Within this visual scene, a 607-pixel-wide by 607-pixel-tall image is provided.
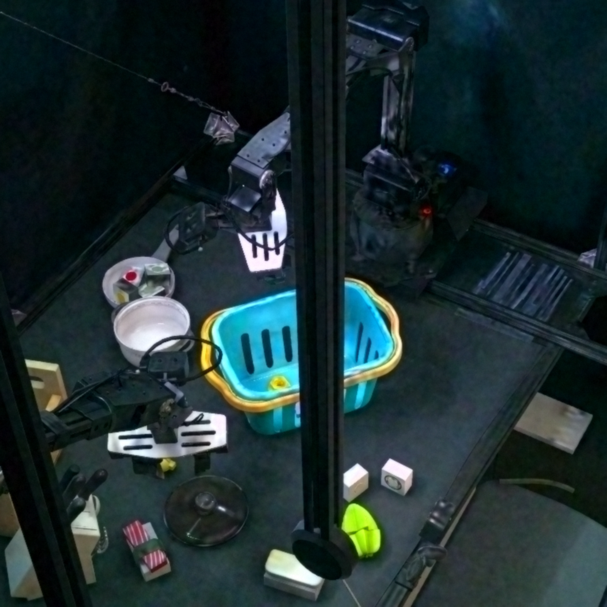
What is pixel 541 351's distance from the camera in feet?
6.136

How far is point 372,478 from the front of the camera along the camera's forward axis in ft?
5.606

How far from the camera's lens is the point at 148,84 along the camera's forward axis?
2.018m

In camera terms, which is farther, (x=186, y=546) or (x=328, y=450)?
(x=186, y=546)

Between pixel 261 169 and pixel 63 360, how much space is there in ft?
1.818

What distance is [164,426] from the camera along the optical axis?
1.468m

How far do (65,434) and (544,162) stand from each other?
100.2cm

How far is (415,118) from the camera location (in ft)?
6.810

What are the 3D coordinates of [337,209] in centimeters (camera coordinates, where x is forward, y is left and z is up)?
(61.1, -1.7, 4.7)

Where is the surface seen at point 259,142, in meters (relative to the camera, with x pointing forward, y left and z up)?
(1.526, 0.055, 0.203)

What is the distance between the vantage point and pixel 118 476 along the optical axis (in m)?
1.720

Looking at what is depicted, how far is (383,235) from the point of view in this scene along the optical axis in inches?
75.23

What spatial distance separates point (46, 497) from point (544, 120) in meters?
1.357

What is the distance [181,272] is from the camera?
2.009m

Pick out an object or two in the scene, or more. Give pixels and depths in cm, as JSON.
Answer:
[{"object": "flat square slab", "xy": [559, 424], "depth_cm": 203.0}, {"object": "smoked pot lid", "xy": [206, 503], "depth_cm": 164.5}, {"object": "toy sushi", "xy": [144, 548], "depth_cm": 159.4}]

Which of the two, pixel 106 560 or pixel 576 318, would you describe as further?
pixel 576 318

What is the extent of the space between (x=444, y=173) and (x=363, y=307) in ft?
1.199
